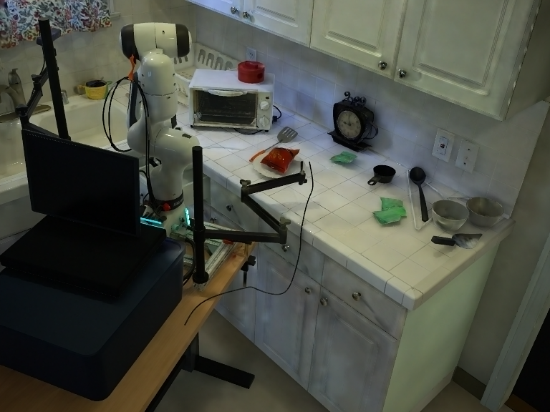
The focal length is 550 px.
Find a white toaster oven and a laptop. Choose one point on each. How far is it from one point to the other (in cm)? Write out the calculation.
White toaster oven: at (253, 108), depth ≈ 242.3 cm
Laptop: at (102, 260), depth ≈ 154.7 cm
Gap across the image ≈ 69.5 cm
Depth gap = 242.3 - 154.7 = 87.6 cm
Distance = sqrt(gap across the image^2 + depth gap^2) = sqrt(69.5^2 + 87.6^2) = 111.8 cm
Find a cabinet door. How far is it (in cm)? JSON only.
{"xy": [274, 326], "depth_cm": 232.8}
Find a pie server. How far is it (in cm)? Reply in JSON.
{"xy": [467, 244], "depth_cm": 188.2}
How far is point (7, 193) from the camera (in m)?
2.035
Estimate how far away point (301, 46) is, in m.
2.490
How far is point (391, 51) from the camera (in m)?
1.772
